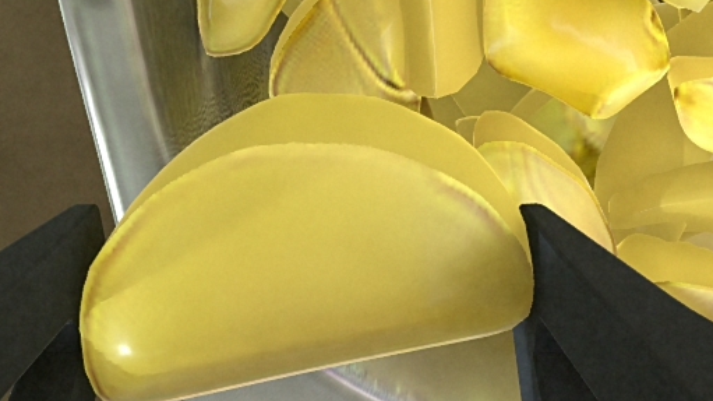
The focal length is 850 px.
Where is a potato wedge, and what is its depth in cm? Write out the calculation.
Location: (405, 250)
Edge pixels: (86, 277), (506, 190)
Size in pixels = sqrt((506 - 86)^2 + (277 - 190)^2) = 429 px
Physical size ≈ 4.8 cm
Depth = focal length * physical size / size in pixels = 850 * 4.8 / 429 = 9.5 cm
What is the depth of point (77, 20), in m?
0.14
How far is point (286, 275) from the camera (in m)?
0.09
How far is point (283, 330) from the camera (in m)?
0.09
